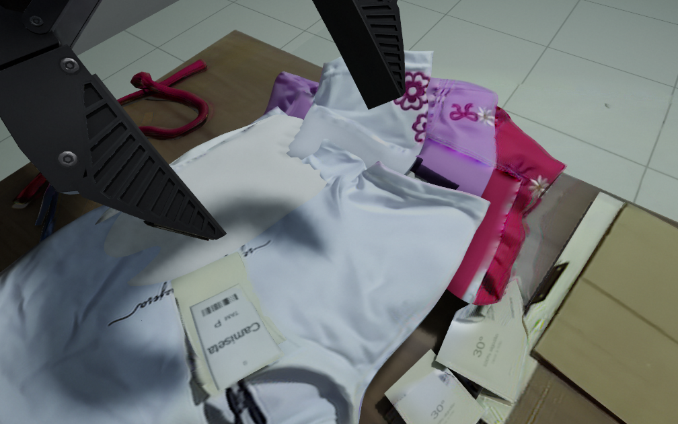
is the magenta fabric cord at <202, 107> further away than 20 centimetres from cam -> Yes
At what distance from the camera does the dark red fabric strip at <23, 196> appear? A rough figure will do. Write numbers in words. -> Thirty-seven centimetres
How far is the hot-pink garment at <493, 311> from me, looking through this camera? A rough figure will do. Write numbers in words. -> Twenty-eight centimetres
